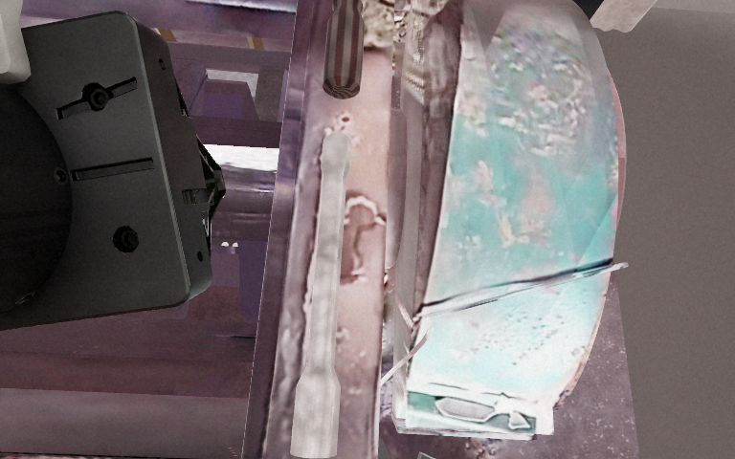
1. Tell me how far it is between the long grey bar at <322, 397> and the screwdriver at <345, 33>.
approximately 18.0 cm
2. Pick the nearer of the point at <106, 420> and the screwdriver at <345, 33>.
the screwdriver at <345, 33>
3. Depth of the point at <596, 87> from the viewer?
approximately 33.6 cm
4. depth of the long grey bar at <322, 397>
approximately 17.1 cm
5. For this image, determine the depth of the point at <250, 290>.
approximately 59.0 cm
